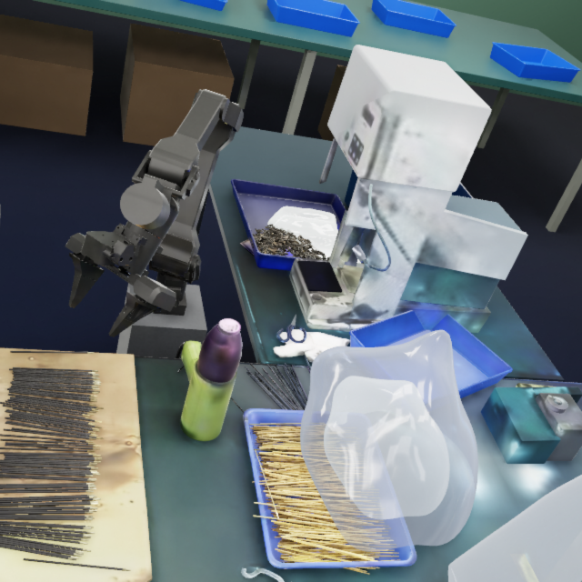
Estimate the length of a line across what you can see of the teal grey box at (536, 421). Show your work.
Actual size: about 14.6 cm
Endpoints: (536, 387), (537, 463)
Apparent size = sqrt((537 - 536)^2 + (463 - 387)^2) = 76 px
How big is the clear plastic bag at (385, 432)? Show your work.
Actual size: about 29.7 cm
Endpoints: (372, 347), (404, 546)
Apparent size = sqrt((404 - 372)^2 + (546 - 347)^2) = 202 px
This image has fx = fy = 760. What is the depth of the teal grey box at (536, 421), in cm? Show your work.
Distance from the camera = focal length * actual size / apparent size = 760 * 14.6 / 76 = 146.0 cm
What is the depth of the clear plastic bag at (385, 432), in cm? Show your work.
Distance from the camera = focal length * actual size / apparent size = 760 * 29.7 / 202 = 111.7 cm
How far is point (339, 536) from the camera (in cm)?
108.3
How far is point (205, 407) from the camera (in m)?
1.144
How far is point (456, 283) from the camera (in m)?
1.553
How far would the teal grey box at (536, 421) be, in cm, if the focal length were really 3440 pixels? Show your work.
Distance from the camera = focal length * actual size / apparent size = 3440 * 14.6 / 76 = 660.8 cm
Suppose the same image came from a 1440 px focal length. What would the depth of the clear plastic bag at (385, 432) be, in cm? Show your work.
Distance from the camera = focal length * actual size / apparent size = 1440 * 29.7 / 202 = 211.7 cm
